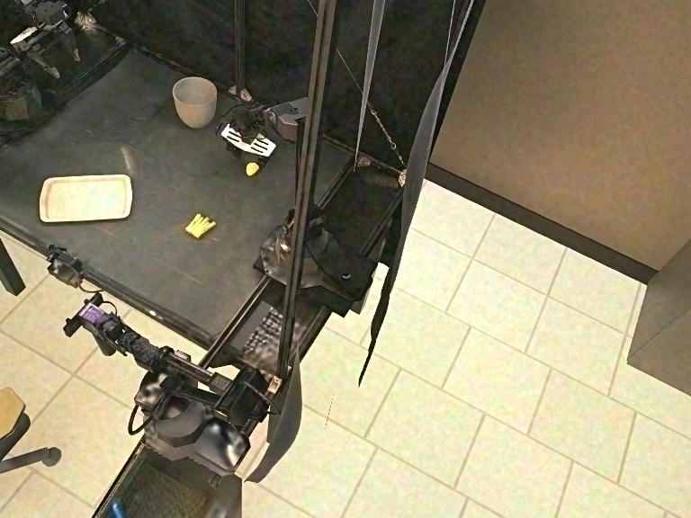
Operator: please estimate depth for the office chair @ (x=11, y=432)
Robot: 1.45 m.
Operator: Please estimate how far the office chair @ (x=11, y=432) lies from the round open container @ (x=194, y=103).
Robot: 1.03 m.
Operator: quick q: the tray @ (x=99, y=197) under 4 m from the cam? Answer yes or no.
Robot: Yes.
